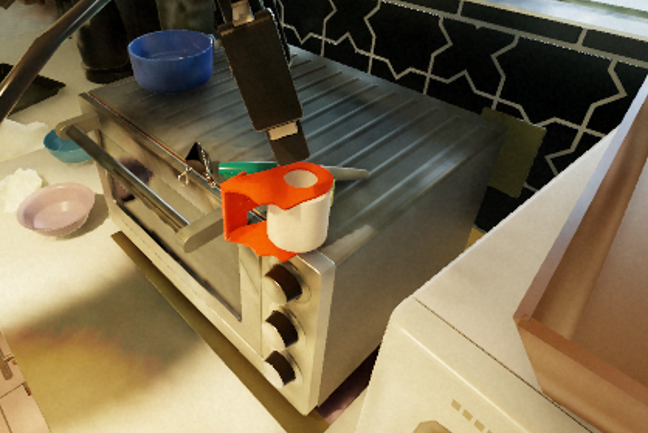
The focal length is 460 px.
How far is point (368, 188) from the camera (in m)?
0.422
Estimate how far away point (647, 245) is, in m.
0.282
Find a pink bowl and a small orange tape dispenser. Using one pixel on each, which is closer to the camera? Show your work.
Pink bowl: pixel (72, 202), depth ~ 78.2 cm
Small orange tape dispenser: pixel (299, 200), depth ~ 32.5 cm
Comparison: 32.5 < 78.2
Answer: small orange tape dispenser
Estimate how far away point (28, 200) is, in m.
0.745
